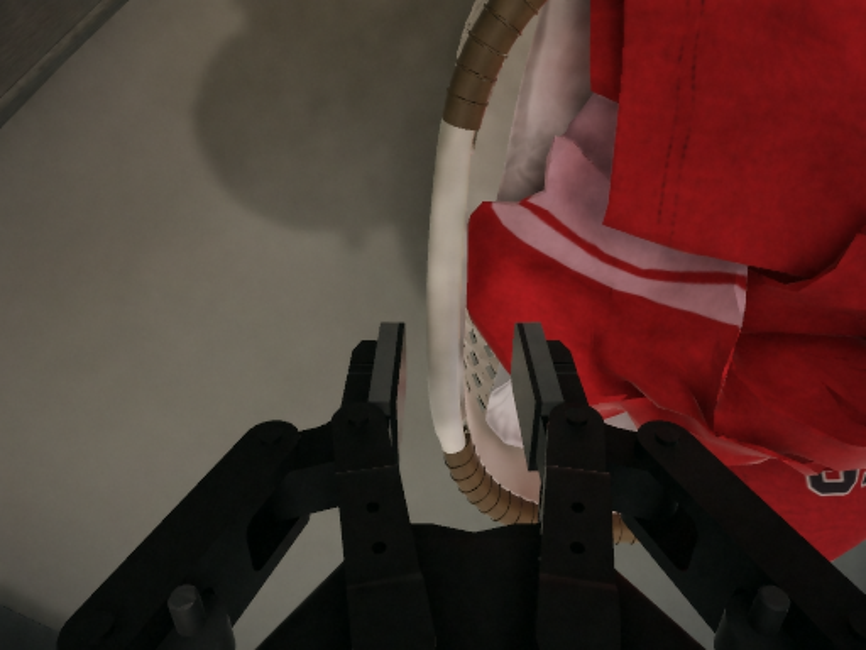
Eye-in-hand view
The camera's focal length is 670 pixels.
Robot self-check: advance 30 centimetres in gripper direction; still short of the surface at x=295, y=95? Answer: No
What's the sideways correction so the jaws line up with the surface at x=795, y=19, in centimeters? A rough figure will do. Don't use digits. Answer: Nine centimetres to the right
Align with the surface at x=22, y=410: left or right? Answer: Left
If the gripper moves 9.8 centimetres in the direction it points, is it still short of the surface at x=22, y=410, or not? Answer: Yes
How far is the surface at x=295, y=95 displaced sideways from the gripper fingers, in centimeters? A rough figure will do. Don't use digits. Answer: Seven centimetres to the left
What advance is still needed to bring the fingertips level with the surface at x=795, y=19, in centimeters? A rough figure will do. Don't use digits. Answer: Five centimetres
